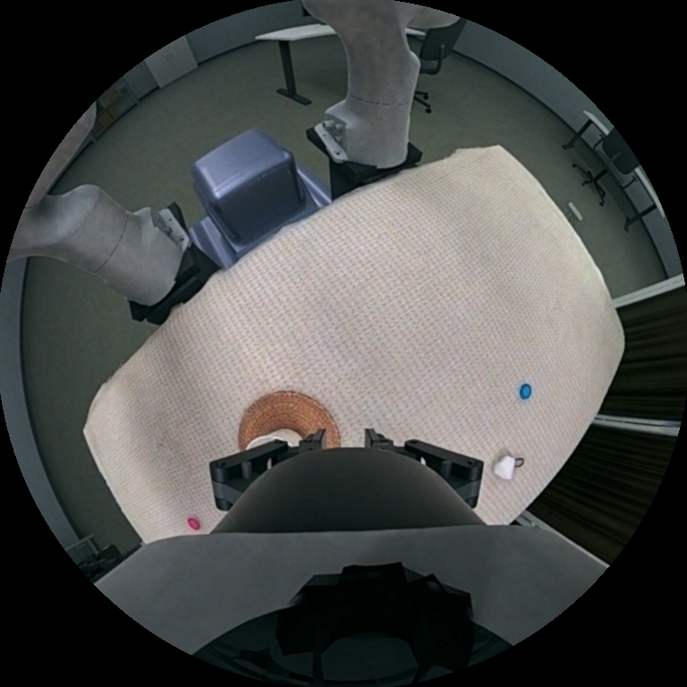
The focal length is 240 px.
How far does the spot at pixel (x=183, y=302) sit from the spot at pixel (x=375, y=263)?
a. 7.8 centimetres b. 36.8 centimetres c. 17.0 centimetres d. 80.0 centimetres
b. 36.8 centimetres
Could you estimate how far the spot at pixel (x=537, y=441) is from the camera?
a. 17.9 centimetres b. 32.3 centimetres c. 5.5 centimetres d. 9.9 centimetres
b. 32.3 centimetres
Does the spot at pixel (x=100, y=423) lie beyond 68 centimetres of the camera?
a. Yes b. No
b. No
